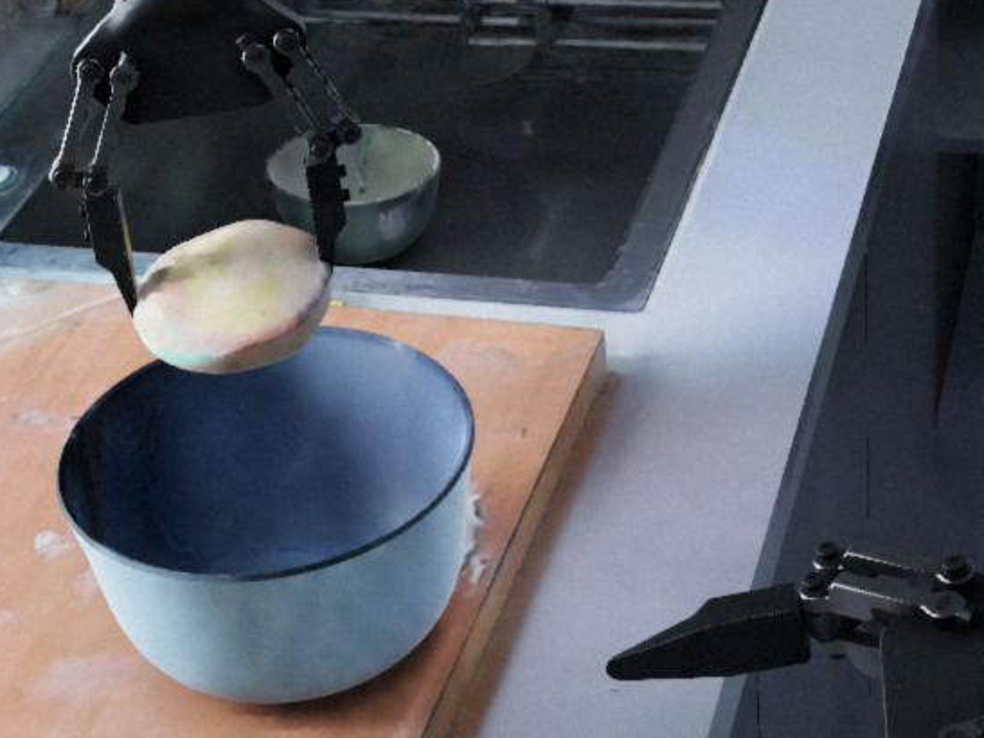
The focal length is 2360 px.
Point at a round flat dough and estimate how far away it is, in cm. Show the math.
Pixel: (281, 290)
Opposite edges: (138, 331), (330, 267)
Size in pixels = √((330 − 138)² + (331 − 267)²) = 202 px
Physical size ≈ 8.1 cm
Distance = focal length × physical size / size in pixels = 2360 × 8.1 / 202 = 94.6 cm
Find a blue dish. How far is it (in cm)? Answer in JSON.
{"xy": [303, 461], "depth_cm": 104.0}
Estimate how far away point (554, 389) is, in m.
1.110
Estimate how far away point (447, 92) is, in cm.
183.7
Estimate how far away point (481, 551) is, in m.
1.016
